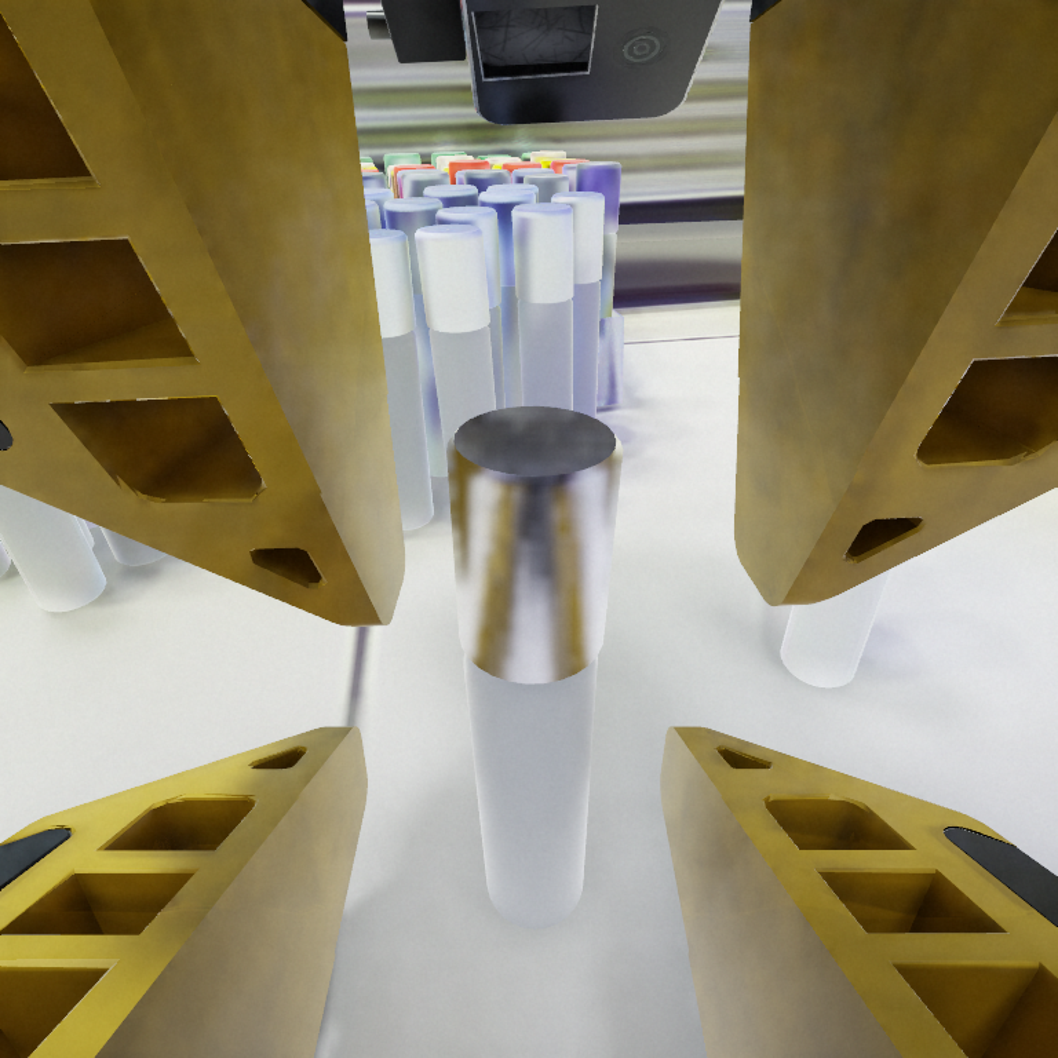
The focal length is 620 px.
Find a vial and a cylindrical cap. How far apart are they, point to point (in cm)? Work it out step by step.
Vial: pixel (469, 305), depth ≈ 15.1 cm
Cylindrical cap: pixel (532, 573), depth ≈ 5.5 cm
Offset across the image ≈ 6.0 cm
Depth offset = 15.1 − 5.5 = 9.6 cm
Distance = √(offset across the image² + depth offset²) = √(6.0² + 9.6²) = 11.3 cm
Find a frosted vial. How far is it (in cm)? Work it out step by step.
Position in the image: (544, 798)
Opposite edges: (476, 790), (589, 793)
Apparent span = √((589 − 476)² + (793 − 790)²) = 113 px
True span ≈ 1.5 cm
Distance = focal length × true span / apparent span = 620 × 1.5 / 113 = 8.2 cm
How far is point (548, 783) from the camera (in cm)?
7.4
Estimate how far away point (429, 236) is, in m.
0.14
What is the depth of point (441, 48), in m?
0.11
